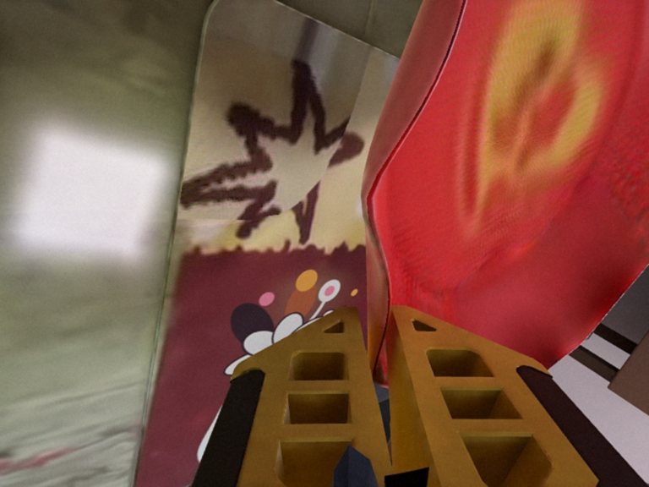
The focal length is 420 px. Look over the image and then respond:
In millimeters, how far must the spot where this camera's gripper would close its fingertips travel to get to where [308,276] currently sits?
155

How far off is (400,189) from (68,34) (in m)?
0.115

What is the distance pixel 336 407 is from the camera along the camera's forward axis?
0.245 ft

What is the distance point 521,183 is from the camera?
0.539 ft

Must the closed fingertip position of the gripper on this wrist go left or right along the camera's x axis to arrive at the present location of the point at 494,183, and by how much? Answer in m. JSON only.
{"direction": "right", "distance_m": 0.050}

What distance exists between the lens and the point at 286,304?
262 mm

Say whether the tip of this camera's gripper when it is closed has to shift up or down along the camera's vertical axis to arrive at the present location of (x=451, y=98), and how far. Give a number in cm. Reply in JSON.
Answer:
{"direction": "up", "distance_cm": 6.0}

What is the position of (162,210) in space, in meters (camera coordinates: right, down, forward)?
(-0.070, -0.014, 0.182)

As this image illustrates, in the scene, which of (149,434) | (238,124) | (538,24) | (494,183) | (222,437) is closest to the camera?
(222,437)

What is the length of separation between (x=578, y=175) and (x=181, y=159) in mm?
174

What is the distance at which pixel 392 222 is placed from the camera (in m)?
0.132

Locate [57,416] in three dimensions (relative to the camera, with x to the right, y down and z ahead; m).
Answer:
(-0.126, 0.082, 0.199)

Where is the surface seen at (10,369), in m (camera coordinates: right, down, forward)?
(-0.130, 0.052, 0.174)

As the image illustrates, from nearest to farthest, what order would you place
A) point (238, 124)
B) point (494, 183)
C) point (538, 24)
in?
1. point (538, 24)
2. point (494, 183)
3. point (238, 124)

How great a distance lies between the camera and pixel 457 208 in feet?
0.484

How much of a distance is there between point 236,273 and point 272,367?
14.9cm

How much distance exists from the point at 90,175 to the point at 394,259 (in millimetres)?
116

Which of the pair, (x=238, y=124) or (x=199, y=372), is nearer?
(x=238, y=124)

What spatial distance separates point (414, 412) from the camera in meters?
0.071

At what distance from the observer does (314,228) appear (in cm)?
24.4

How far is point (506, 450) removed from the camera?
0.065 metres

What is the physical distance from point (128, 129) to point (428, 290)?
128 millimetres

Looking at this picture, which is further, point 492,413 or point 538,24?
point 538,24

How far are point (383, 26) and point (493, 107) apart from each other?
0.333 ft

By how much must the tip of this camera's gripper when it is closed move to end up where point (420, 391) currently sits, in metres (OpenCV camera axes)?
(0.004, 0.007, -0.037)

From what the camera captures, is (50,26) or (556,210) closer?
(50,26)

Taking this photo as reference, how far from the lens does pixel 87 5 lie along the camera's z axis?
0.435 feet
